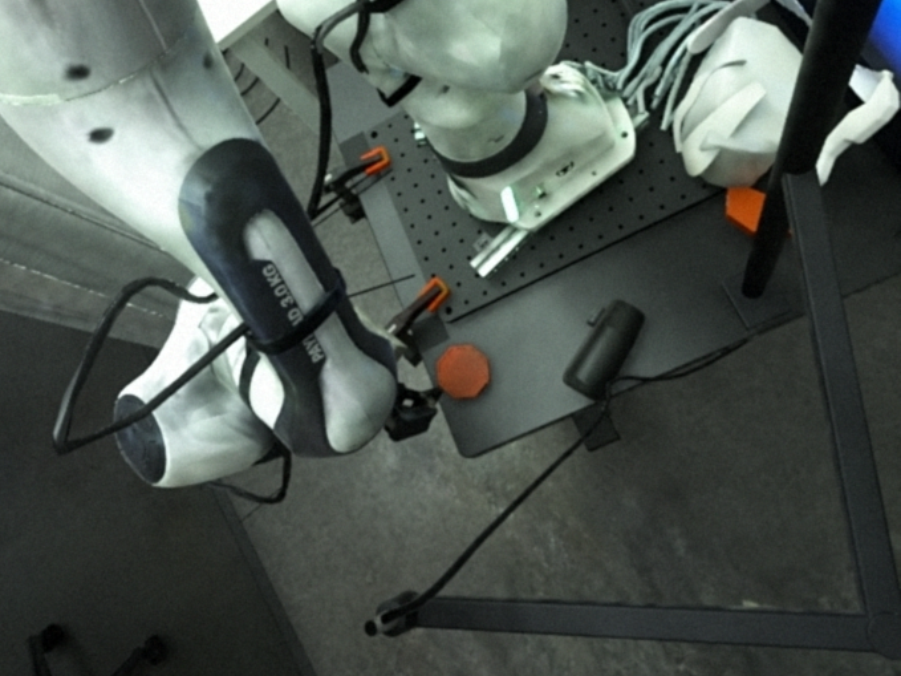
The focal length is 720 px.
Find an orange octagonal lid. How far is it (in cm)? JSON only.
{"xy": [457, 380], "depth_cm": 87.4}
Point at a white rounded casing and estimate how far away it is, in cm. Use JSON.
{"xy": [734, 145], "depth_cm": 72.7}
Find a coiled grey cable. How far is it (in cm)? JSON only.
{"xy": [654, 67], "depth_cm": 84.7}
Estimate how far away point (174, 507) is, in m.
1.913
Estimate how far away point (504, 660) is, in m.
1.527
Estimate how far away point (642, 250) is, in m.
0.841
